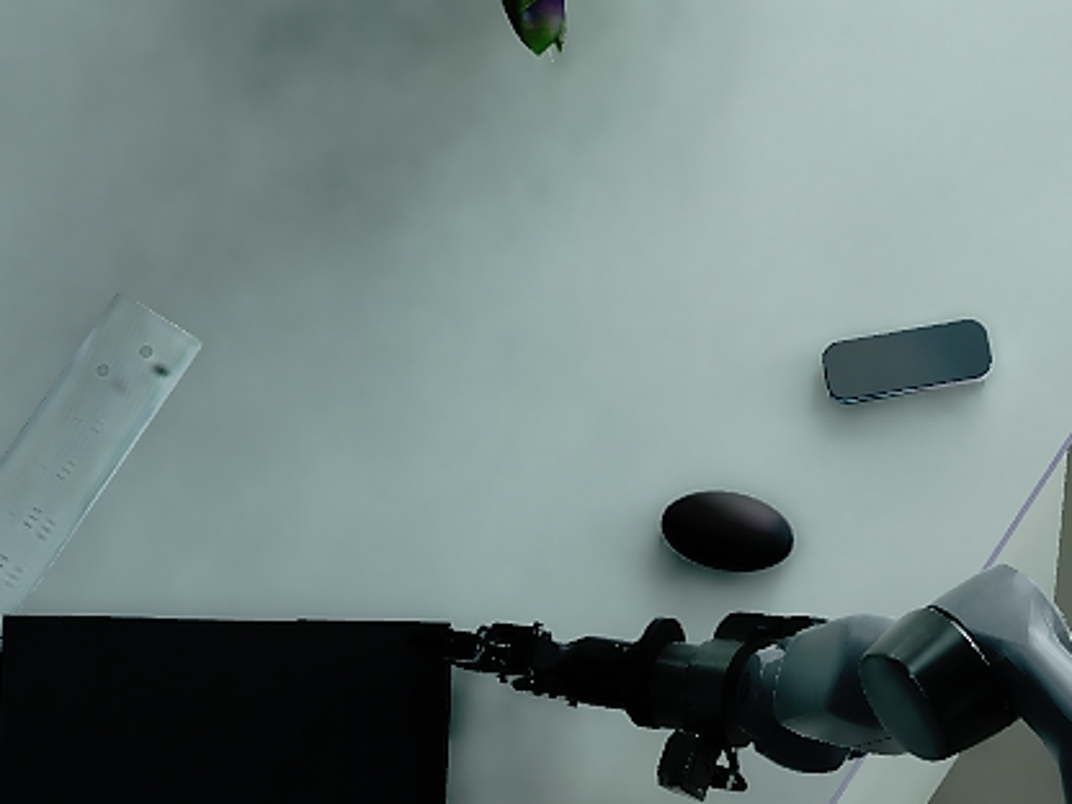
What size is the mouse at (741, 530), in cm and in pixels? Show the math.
Physical span ≈ 9.7 cm
Edges: (659, 530), (793, 530)
Span in pixels = 793 - 659 = 134 px
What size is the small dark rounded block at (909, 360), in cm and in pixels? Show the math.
Physical span ≈ 12.2 cm
Edges: (824, 376), (989, 347)
Span in pixels = √((989 - 824)² + (376 - 347)²) = 168 px
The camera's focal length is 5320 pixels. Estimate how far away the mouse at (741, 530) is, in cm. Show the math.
Distance = focal length × physical span / span in pixels = 5320 × 9.7 / 134 = 385.1 cm
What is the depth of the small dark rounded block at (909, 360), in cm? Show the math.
Distance = focal length × physical span / span in pixels = 5320 × 12.2 / 168 = 386.3 cm
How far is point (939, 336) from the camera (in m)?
3.890
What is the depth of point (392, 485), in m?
3.888
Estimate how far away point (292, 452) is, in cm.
389.7
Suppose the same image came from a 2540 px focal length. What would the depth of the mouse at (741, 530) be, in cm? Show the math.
Distance = focal length × physical span / span in pixels = 2540 × 9.7 / 134 = 183.9 cm
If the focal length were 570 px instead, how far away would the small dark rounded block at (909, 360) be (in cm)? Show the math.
Distance = focal length × physical span / span in pixels = 570 × 12.2 / 168 = 41.4 cm
